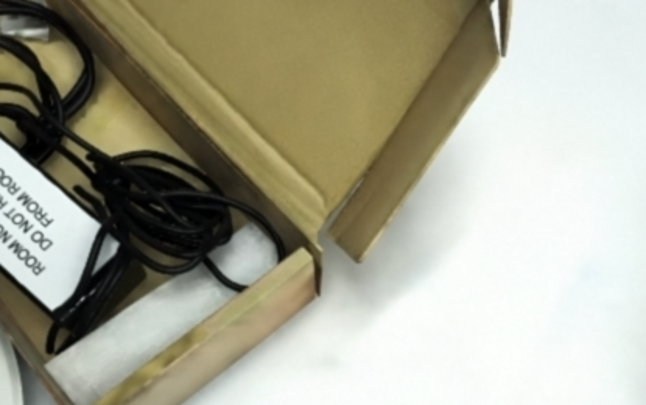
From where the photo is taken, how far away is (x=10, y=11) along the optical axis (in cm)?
41.9

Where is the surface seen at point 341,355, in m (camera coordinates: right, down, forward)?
(0.009, 0.072, 0.343)

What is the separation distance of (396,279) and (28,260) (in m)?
0.168

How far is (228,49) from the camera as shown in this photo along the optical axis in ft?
1.150

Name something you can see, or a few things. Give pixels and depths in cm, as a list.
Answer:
- coiled black cable (106, 169): 35.8 cm

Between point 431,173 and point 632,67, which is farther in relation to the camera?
point 632,67

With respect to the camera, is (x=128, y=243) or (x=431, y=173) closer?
(x=128, y=243)

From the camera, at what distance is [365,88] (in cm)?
31.8

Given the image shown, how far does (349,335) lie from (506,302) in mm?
77

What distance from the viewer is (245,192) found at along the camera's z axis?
1.164 ft

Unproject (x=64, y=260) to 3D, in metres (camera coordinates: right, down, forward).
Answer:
(-0.113, 0.026, 0.331)

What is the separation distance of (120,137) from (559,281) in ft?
0.771

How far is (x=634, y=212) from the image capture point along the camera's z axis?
1.244ft

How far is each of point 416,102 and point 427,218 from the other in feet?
0.304

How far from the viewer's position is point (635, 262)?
36.5 cm

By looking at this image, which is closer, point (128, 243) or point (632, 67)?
point (128, 243)

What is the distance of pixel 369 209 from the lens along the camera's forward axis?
0.300 metres

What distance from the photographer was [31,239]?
334mm
